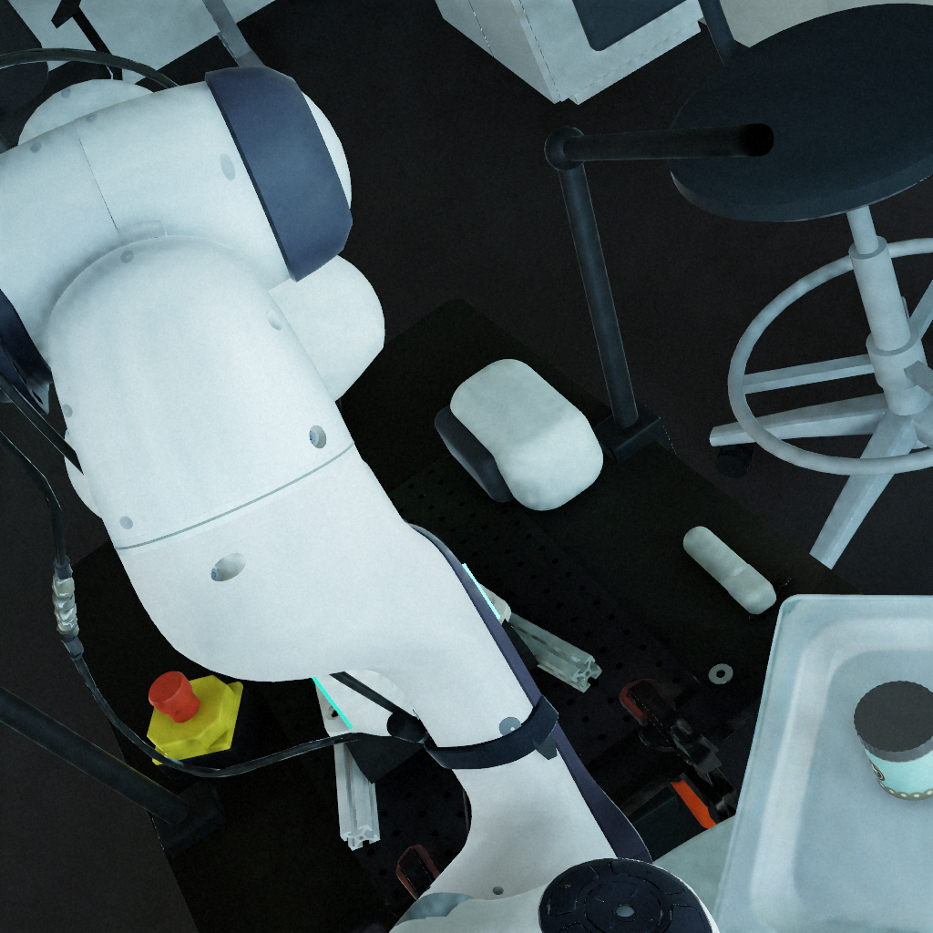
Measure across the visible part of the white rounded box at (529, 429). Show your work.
Physical size ~ 11.8 cm
Endpoints: (475, 479), (565, 398)
Apparent size = sqrt((565 - 475)**2 + (479 - 398)**2) = 121 px
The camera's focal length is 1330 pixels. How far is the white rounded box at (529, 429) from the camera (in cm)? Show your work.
Distance from the camera = focal length * physical size / apparent size = 1330 * 11.8 / 121 = 129.7 cm
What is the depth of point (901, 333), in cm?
191.2
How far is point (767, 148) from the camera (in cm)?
91.5
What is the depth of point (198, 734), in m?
1.191
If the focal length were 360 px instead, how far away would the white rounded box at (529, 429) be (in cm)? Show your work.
Distance from the camera = focal length * physical size / apparent size = 360 * 11.8 / 121 = 35.1 cm
